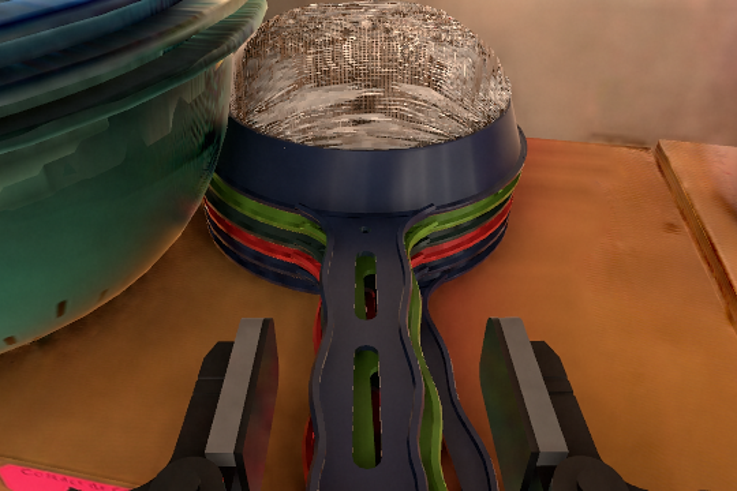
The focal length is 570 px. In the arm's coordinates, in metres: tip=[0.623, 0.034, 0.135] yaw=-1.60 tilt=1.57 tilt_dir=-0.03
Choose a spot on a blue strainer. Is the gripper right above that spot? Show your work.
Blue strainer: at (317, 173)
Where the gripper would land: (376, 452)
Offset right in the image ≈ -0.020 m
Offset up in the image ≈ 0.093 m
Image right, in the arm's axes = (cos(yaw), sin(yaw)) = (cos(-1.60), sin(-1.60)) = (-0.029, -1.000)
Image up, in the arm's axes = (-sin(yaw), cos(yaw)) = (1.000, -0.029)
Move = offset right · image right + offset up · image up = -0.020 · (-0.029, -1.000) + 0.093 · (1.000, -0.029) = (0.094, 0.017) m
Target = tip + move = (0.623, 0.034) + (0.094, 0.017) = (0.717, 0.051) m
Distance to move = √(0.094² + 0.017²) = 0.096 m
Lined up (within 0.02 m)? 0.096 ≥ 0.02, so no
